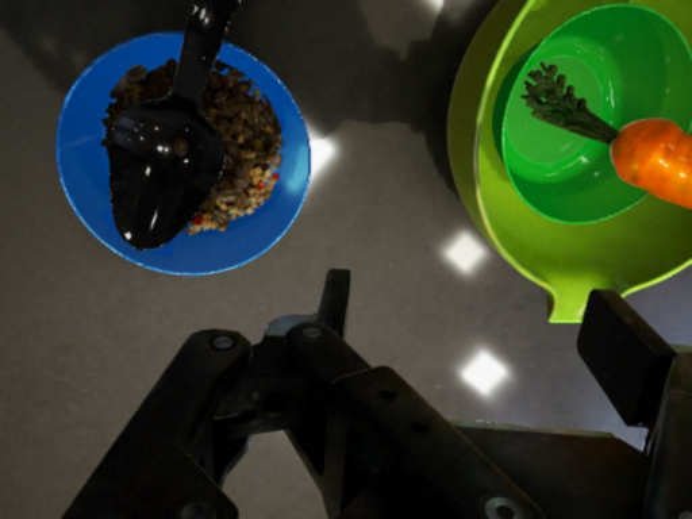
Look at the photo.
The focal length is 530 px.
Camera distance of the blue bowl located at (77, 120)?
10 inches
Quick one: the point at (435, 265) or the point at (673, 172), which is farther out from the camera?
the point at (435, 265)
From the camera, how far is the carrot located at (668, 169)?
11 inches
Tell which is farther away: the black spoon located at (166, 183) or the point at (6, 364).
the point at (6, 364)
